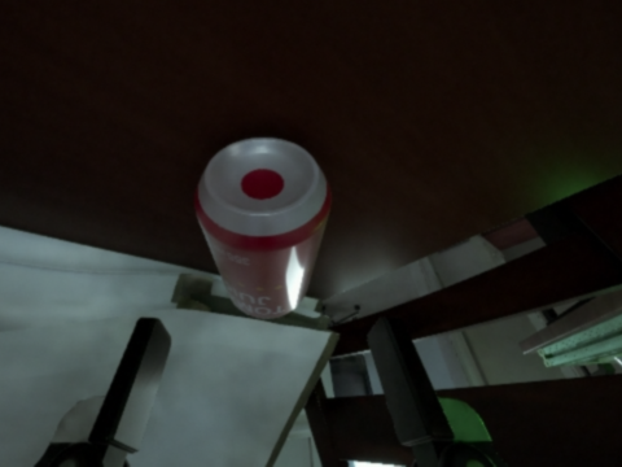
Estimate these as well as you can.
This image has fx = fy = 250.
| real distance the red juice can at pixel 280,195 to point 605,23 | 140 mm |
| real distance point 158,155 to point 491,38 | 159 mm |
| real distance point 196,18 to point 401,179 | 137 mm |
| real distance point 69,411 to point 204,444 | 276 mm |
